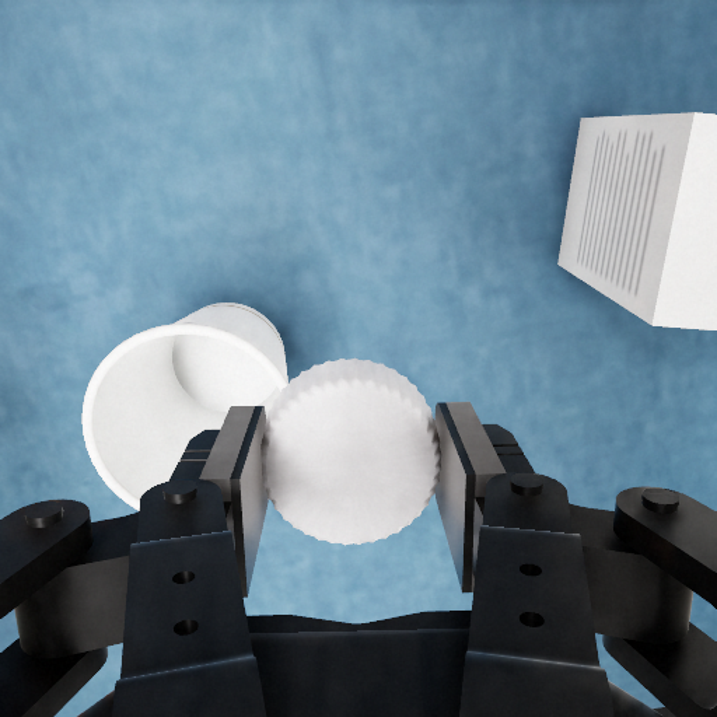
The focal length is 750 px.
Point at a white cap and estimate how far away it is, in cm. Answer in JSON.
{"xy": [359, 479], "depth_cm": 14.8}
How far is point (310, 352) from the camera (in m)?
0.34
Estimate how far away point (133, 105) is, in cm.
31.2
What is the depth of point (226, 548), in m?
0.09
